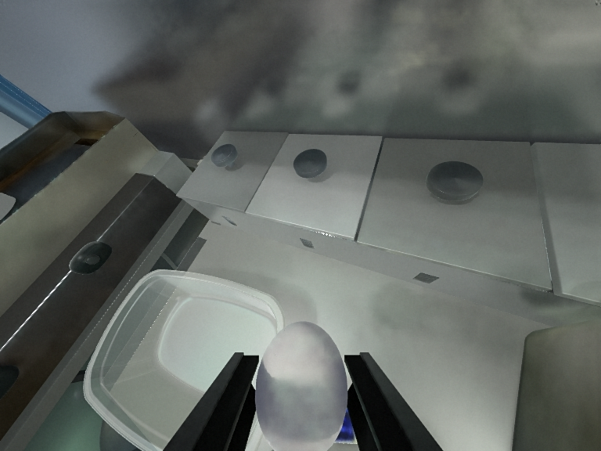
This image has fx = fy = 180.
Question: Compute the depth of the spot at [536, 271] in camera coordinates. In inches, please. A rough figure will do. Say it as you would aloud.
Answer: Six inches

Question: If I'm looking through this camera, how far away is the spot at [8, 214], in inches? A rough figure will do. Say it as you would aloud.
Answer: Fourteen inches

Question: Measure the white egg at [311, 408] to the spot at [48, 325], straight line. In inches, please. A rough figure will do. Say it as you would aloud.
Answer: Twenty inches

